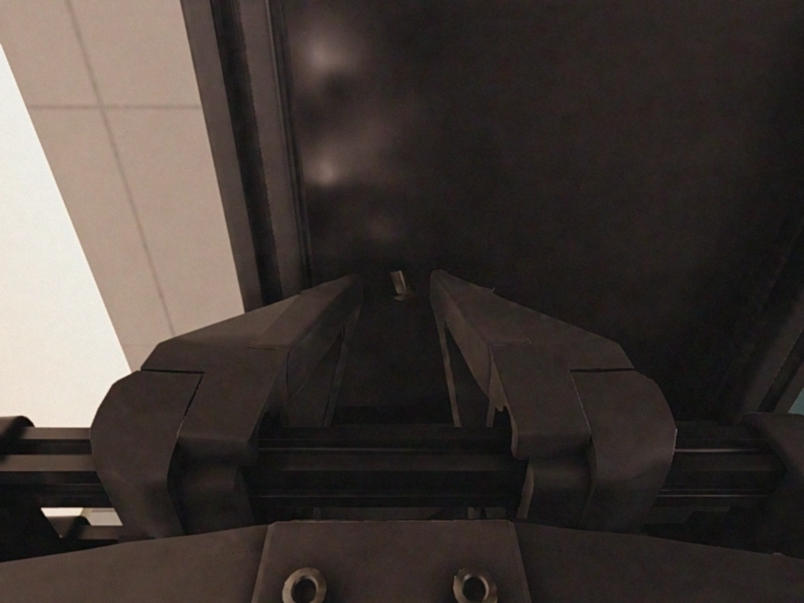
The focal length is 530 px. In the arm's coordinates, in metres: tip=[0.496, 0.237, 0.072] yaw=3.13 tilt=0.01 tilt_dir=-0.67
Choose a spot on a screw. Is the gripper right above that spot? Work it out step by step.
Screw: pixel (396, 275)
Where the gripper would land: (396, 274)
Error right in the image ≈ 0.001 m
Error up in the image ≈ -0.001 m
Image right, in the arm's axes = (cos(yaw), sin(yaw)) = (cos(3.13), sin(3.13)) = (-1.000, 0.012)
Image up, in the arm's axes = (-sin(yaw), cos(yaw)) = (-0.012, -1.000)
Move = error right × image right + error up × image up = 0.001 × (-1.000, 0.012) + (-0.001) × (-0.012, -1.000) = (-0.001, 0.001) m
Target = tip + move = (0.496, 0.237) + (-0.001, 0.001) = (0.495, 0.238) m
Distance to move = √((-0.001)² + 0.001²) = 0.001 m
Lined up (within 0.02 m)? 0.001 < 0.02, so yes
